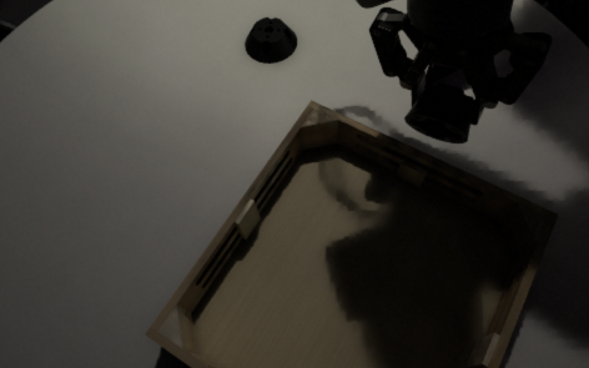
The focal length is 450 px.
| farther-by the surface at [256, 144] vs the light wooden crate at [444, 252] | 3.0 inches |
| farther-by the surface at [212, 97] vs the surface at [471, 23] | 11.0 inches |
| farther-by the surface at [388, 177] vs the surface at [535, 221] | 3.4 inches |
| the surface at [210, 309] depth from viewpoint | 18.2 inches |
